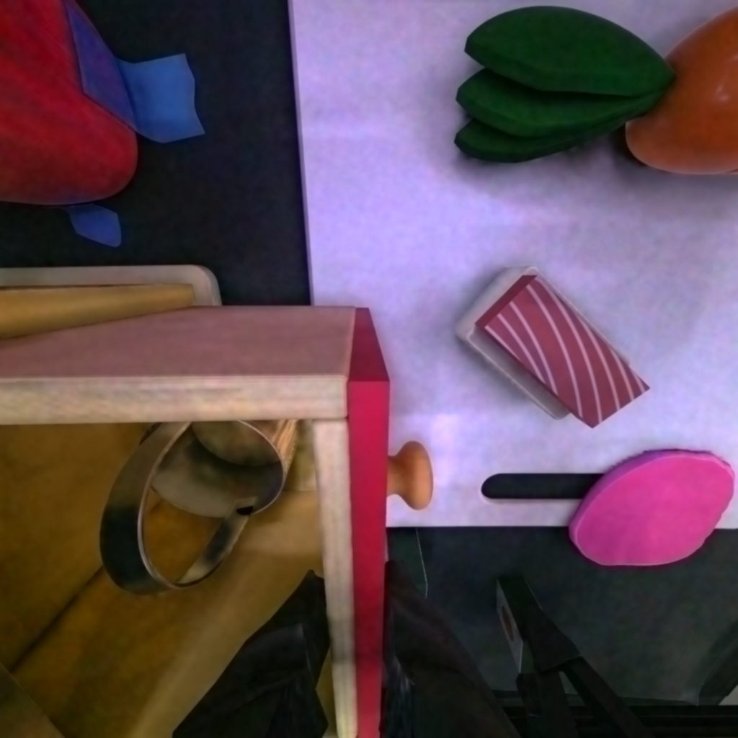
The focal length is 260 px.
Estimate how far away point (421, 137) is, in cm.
10.1
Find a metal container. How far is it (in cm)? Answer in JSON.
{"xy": [206, 481], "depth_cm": 12.8}
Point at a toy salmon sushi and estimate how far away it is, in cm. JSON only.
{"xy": [530, 325], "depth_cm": 9.3}
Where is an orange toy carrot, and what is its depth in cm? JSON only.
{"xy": [592, 68], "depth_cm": 7.2}
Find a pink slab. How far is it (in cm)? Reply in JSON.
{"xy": [685, 484], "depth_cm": 15.1}
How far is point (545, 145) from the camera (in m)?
0.08
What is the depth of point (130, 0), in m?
0.09
